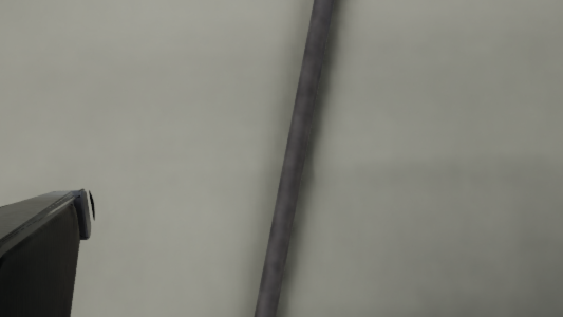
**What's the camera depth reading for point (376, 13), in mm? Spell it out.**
One hundred sixty-four millimetres.

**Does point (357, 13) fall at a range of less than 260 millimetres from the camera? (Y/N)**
Y.

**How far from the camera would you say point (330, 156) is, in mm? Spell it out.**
One hundred fifty-nine millimetres.

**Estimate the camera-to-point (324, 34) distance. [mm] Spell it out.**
One hundred fifty-nine millimetres.

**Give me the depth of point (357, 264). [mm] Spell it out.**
One hundred fifty-six millimetres.

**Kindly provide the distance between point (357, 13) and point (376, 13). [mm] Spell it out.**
Three millimetres.

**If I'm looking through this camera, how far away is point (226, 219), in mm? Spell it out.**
One hundred fifty-eight millimetres.

